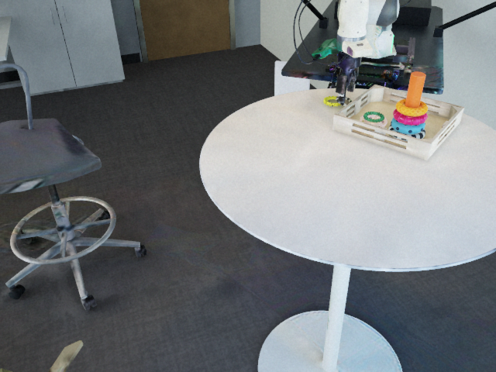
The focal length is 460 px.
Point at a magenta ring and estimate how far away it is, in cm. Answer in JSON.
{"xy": [400, 115], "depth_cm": 133.5}
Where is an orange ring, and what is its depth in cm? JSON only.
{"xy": [402, 102], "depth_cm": 134.7}
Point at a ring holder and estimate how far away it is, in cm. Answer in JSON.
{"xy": [415, 91], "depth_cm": 129.5}
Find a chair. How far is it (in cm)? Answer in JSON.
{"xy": [30, 156], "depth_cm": 197.5}
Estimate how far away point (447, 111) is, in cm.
146.3
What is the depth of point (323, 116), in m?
1.515
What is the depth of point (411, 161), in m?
1.285
